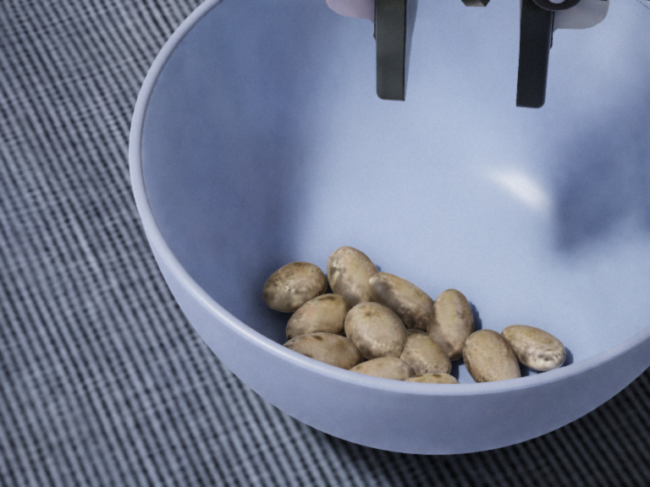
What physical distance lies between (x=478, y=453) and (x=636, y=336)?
0.267ft

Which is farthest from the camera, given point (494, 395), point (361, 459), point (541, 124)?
point (541, 124)

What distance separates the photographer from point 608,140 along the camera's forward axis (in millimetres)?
497

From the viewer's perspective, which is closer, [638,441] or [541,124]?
[638,441]

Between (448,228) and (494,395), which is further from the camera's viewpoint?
(448,228)

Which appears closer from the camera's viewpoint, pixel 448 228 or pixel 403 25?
pixel 403 25

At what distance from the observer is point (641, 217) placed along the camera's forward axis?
48.7 cm

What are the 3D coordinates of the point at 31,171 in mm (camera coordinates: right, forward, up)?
(-86, 531, 21)

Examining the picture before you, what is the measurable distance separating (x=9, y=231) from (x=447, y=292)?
127 millimetres

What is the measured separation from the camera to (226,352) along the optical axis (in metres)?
0.422

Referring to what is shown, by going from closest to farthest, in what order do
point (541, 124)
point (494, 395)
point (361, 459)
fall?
point (494, 395), point (361, 459), point (541, 124)

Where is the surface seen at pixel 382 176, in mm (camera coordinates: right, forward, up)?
(16, 517, 19)

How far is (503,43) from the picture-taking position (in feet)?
1.657

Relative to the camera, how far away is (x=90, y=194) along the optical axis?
1.725ft

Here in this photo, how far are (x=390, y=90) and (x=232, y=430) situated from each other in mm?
106

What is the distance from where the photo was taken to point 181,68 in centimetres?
46.7

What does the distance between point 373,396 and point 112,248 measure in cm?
13.7

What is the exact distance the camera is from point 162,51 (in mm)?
458

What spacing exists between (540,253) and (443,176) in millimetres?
37

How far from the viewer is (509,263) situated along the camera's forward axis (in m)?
0.502

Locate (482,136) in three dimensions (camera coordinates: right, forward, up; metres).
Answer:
(0.045, 0.516, 0.030)

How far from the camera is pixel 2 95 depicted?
548 millimetres

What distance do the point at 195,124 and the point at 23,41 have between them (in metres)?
0.106
